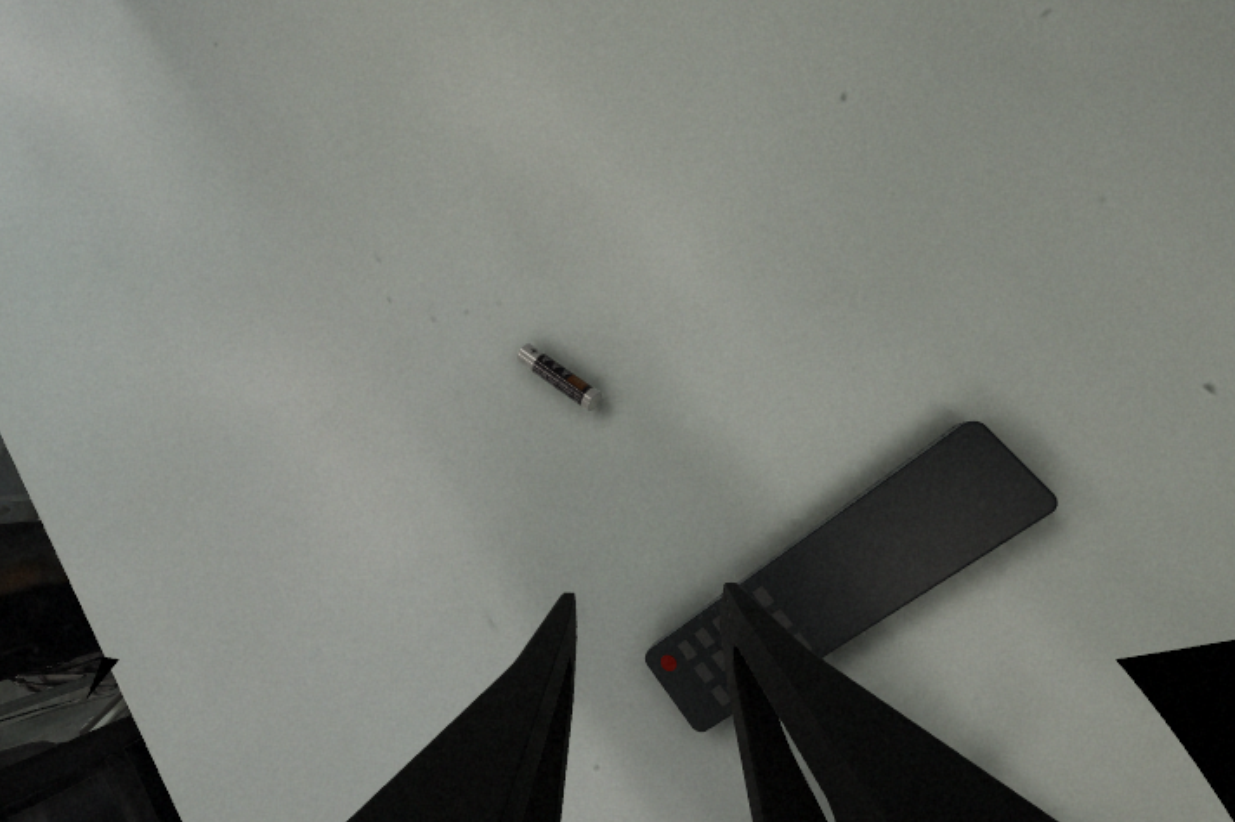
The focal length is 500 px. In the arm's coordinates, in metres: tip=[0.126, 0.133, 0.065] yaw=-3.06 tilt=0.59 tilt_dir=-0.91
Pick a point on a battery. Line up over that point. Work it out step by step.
Battery: pixel (575, 387)
Spot straight below the gripper: (708, 544)
Gap right in the image ~ -0.057 m
Gap up in the image ~ 0.067 m
Image right, in the arm's axes = (cos(yaw), sin(yaw)) = (cos(-3.06), sin(-3.06)) = (-0.997, -0.082)
Image up, in the arm's axes = (-sin(yaw), cos(yaw)) = (0.082, -0.997)
Move = gap right * image right + gap up * image up = -0.057 * (-0.997, -0.082) + 0.067 * (0.082, -0.997) = (0.062, -0.062) m
Goal = tip + move = (0.126, 0.133) + (0.062, -0.062) = (0.188, 0.071) m
Distance to move = sqrt(0.062**2 + (-0.062)**2) = 0.088 m
Lined up already (within 0.02 m)? 0.088 >= 0.02, so no
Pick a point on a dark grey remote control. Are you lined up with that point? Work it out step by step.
Dark grey remote control: pixel (904, 552)
Spot straight below the gripper: (708, 544)
Gap right in the image ~ 0.071 m
Gap up in the image ~ 0.004 m
Image right, in the arm's axes = (cos(yaw), sin(yaw)) = (cos(-3.06), sin(-3.06)) = (-0.997, -0.082)
Image up, in the arm's axes = (-sin(yaw), cos(yaw)) = (0.082, -0.997)
Move = gap right * image right + gap up * image up = 0.071 * (-0.997, -0.082) + 0.004 * (0.082, -0.997) = (-0.070, -0.010) m
Goal = tip + move = (0.126, 0.133) + (-0.070, -0.010) = (0.056, 0.123) m
Distance to move = sqrt((-0.070)**2 + (-0.010)**2) = 0.071 m
Lined up (within 0.02 m)? 0.071 >= 0.02, so no
